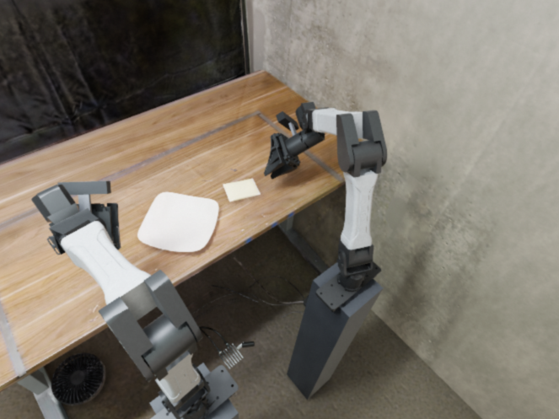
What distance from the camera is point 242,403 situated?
1608 mm

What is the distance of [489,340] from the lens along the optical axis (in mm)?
1399

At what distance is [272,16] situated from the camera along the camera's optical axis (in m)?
1.541

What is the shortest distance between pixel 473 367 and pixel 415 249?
55.3 centimetres

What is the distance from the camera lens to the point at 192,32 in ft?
4.708

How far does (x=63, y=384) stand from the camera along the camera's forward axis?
1.557 meters

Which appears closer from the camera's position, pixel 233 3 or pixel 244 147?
pixel 244 147

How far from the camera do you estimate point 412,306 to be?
1663 millimetres

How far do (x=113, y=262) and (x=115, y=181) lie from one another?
30.97 inches

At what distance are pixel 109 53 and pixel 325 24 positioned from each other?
75.4cm

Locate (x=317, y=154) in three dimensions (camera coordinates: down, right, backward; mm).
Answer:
(-201, 139, -1382)

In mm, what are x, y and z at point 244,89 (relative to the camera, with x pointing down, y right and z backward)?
(-516, -154, -1623)

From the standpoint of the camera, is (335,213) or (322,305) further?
(335,213)

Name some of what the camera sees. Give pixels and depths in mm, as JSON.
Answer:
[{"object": "pale yellow sponge", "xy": [250, 188], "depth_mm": 1229}, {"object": "floor fan", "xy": [75, 389], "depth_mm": 1547}, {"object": "white plate", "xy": [192, 227], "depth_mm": 1120}]

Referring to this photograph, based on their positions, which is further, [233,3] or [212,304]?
[212,304]

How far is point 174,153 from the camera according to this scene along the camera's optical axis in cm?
133.2

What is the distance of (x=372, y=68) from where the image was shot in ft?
4.182

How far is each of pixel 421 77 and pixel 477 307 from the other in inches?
33.30
